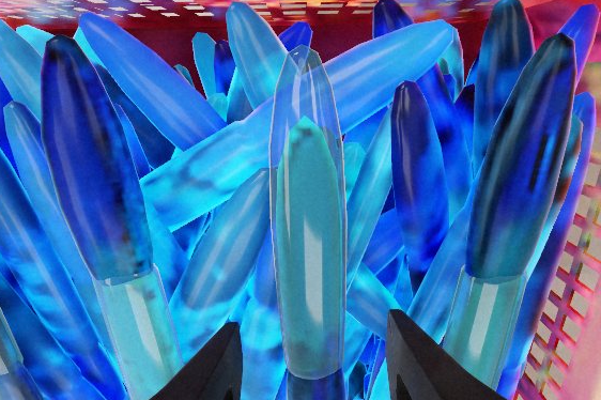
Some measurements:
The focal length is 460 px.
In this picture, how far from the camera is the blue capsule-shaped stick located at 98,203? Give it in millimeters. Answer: Approximately 91 mm.
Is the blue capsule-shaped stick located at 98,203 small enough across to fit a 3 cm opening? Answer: Yes.
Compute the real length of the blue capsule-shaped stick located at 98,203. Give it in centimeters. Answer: About 4.8 cm.
